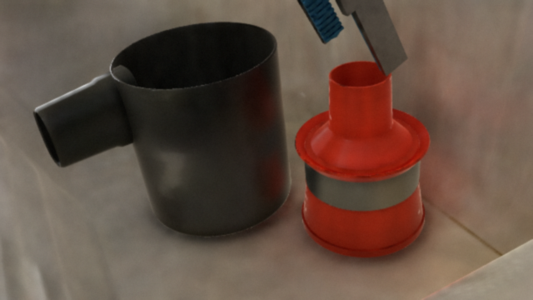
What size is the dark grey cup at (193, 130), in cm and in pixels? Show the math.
True size ≈ 19.2 cm
Edges: (45, 146), (285, 121)
Size in pixels = √((285 − 45)² + (146 − 121)²) = 241 px
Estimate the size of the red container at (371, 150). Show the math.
True size ≈ 15.2 cm
Edges: (362, 61), (362, 257)
Size in pixels = 257 − 61 = 196 px
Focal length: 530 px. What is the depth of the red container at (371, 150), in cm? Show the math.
Depth = focal length × true size / size in pixels = 530 × 15.2 / 196 = 41.1 cm
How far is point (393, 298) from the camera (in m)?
0.383
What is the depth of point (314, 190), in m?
0.414
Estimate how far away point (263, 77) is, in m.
0.400
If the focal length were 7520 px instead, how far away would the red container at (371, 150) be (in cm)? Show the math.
Depth = focal length × true size / size in pixels = 7520 × 15.2 / 196 = 583.2 cm
